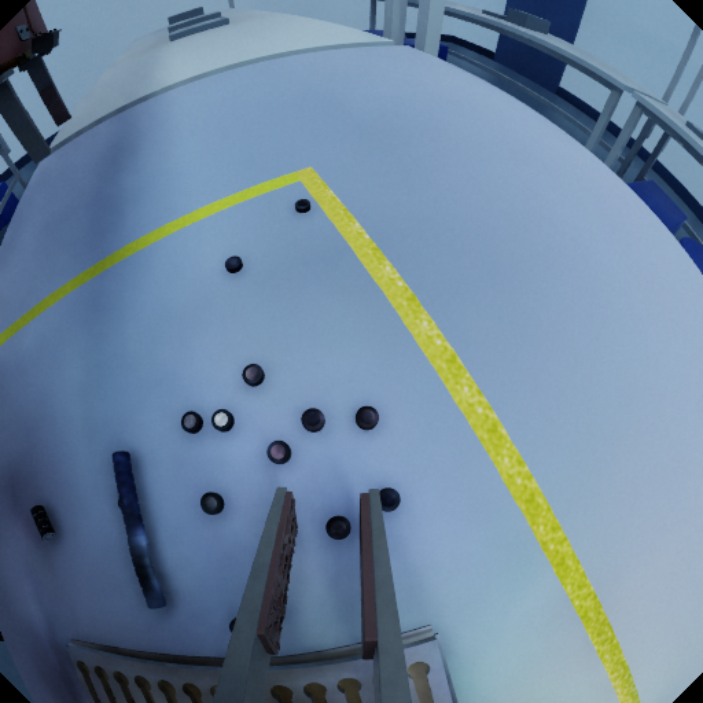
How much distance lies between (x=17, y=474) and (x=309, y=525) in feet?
0.682

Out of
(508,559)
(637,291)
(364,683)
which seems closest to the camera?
(364,683)

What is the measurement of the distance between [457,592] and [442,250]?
0.192 meters

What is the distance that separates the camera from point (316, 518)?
132mm

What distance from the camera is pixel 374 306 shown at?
0.178 m

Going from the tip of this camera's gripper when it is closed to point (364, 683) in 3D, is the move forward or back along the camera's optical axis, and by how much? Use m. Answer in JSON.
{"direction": "back", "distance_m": 0.017}

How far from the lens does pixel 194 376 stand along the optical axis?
0.160 m

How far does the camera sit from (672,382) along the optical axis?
0.516 ft

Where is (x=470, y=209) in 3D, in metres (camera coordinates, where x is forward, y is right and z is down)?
(0.215, 0.087, -0.105)

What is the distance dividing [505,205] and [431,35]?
51.6 cm

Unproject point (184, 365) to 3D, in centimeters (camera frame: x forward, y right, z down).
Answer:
(16.2, -9.1, 0.8)

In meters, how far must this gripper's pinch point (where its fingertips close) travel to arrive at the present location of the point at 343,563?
0.039

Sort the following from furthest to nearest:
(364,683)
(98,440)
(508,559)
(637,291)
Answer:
(637,291) → (98,440) → (508,559) → (364,683)

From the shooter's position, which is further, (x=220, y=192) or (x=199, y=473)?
(x=220, y=192)

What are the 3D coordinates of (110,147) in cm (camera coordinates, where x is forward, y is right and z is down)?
(28.8, -31.6, -26.7)

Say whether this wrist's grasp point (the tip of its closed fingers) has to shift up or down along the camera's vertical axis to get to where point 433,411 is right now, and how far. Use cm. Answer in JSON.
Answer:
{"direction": "up", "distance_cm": 2.8}

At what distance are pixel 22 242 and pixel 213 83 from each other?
1.185 ft

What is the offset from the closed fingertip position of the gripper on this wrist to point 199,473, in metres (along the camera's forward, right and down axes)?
(0.030, -0.065, 0.001)

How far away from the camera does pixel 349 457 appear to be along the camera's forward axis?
0.144 m

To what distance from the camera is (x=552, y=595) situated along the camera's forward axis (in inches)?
4.35

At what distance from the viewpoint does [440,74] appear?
0.361 metres

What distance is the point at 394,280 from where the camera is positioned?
0.185 meters

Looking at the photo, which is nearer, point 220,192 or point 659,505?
point 659,505

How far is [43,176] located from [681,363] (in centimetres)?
78.5

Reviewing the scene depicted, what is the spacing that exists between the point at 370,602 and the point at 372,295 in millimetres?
149

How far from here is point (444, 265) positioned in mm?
191

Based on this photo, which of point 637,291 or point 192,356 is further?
point 637,291
